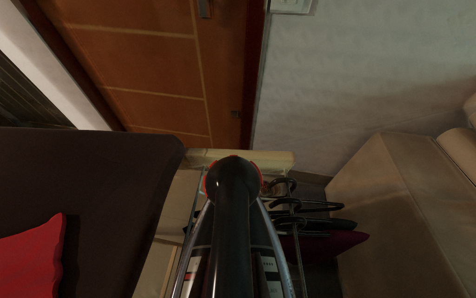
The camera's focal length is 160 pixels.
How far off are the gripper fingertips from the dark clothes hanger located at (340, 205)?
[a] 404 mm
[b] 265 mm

[a]

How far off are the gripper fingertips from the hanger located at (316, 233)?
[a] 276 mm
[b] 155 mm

[a]

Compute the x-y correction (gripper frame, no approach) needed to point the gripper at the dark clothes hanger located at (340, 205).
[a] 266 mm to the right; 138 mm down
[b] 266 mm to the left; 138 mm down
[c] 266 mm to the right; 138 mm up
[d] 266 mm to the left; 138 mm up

[a]

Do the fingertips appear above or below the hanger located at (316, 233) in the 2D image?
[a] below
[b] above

[a]

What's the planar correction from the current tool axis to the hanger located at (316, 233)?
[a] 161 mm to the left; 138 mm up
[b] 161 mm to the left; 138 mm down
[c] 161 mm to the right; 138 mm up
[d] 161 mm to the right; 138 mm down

[d]

